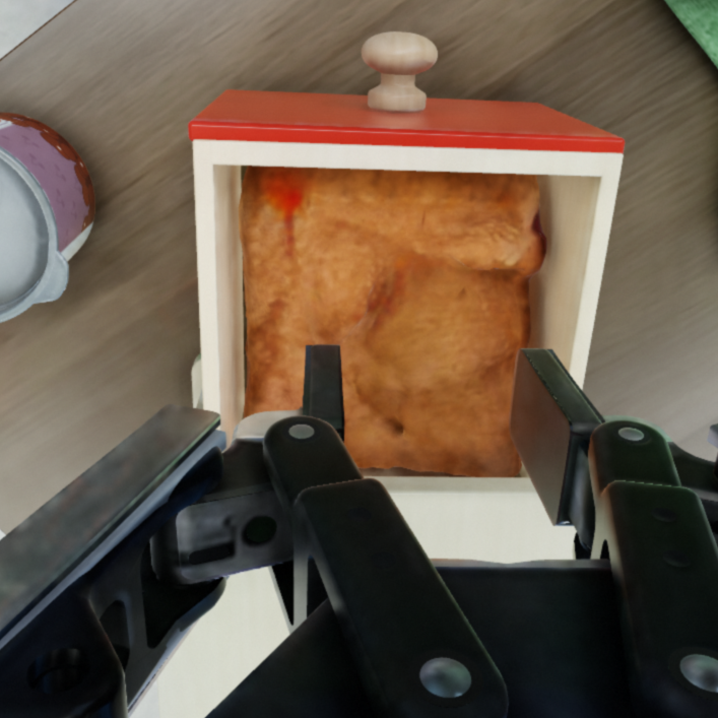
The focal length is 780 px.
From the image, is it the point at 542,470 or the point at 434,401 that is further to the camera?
the point at 434,401

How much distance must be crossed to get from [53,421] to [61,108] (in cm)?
13.3

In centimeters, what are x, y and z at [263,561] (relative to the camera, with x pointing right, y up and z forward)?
(-1.5, -3.2, 12.5)

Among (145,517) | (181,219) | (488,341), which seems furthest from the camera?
(181,219)

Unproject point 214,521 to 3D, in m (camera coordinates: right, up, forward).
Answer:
(-0.022, -0.025, 0.118)

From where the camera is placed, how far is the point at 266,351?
260 mm

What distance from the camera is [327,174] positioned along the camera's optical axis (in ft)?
0.782

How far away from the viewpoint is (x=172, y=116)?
29.0cm

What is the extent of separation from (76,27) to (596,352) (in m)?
0.243

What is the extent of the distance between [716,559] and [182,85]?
254mm

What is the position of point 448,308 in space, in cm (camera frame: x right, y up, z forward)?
(2.9, 1.6, 24.9)

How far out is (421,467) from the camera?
271mm

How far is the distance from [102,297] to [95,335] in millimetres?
18

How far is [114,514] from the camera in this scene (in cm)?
9.6

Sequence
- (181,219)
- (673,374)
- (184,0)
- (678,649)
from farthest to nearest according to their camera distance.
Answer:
(673,374) > (181,219) > (184,0) > (678,649)

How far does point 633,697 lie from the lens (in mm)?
78

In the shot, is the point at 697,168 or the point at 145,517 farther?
the point at 697,168

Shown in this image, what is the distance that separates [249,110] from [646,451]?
6.05 inches

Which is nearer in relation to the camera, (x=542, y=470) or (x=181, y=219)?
(x=542, y=470)

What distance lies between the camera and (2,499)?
1.160 feet

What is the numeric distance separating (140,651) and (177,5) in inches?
9.40

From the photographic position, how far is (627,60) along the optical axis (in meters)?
0.291

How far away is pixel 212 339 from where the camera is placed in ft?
0.725
